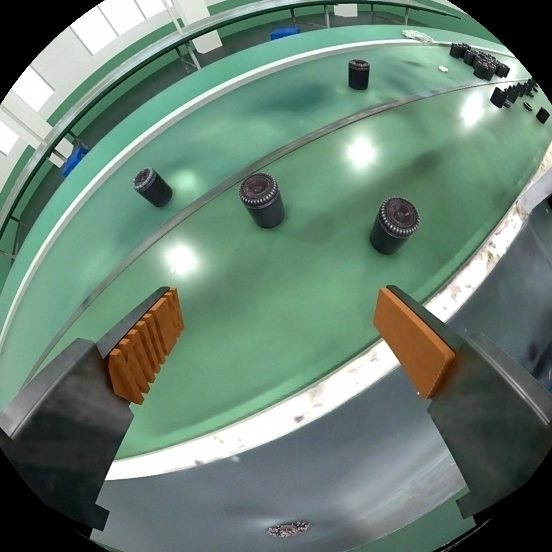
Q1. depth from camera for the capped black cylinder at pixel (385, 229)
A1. 27.2 cm

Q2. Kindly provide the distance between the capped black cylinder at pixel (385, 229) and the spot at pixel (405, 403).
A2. 25.5 cm

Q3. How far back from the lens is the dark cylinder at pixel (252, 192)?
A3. 32.1 cm

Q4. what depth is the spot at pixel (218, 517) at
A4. 23.9 cm

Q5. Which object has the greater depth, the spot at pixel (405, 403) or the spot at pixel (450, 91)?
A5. the spot at pixel (450, 91)

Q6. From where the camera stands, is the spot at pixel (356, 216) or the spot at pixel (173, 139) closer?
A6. the spot at pixel (356, 216)

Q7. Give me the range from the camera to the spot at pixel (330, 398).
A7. 27.7 cm

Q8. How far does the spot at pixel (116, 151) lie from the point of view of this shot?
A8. 57.8 cm

